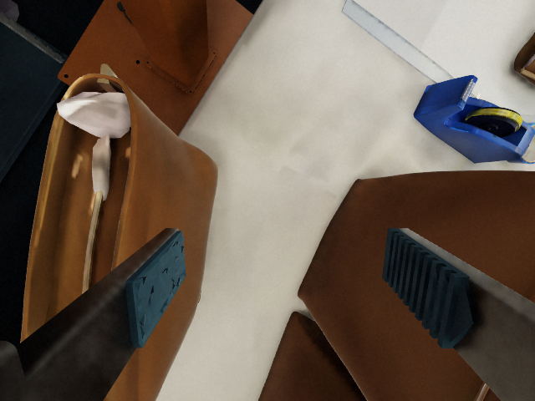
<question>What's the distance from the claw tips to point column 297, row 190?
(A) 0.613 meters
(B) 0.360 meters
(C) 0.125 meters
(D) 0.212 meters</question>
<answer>B</answer>
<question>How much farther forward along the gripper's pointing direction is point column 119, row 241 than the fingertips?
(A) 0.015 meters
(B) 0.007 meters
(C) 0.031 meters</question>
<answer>C</answer>
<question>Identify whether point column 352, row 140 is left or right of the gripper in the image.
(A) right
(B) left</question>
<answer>A</answer>
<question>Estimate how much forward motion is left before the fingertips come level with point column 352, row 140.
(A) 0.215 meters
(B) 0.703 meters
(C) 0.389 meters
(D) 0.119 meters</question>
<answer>C</answer>
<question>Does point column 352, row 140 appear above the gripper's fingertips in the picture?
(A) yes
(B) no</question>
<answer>A</answer>
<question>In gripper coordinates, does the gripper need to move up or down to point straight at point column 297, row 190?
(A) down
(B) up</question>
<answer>A</answer>
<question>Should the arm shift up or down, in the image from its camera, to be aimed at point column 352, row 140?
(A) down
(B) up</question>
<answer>B</answer>
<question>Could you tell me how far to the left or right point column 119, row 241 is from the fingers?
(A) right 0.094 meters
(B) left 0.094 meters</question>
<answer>B</answer>
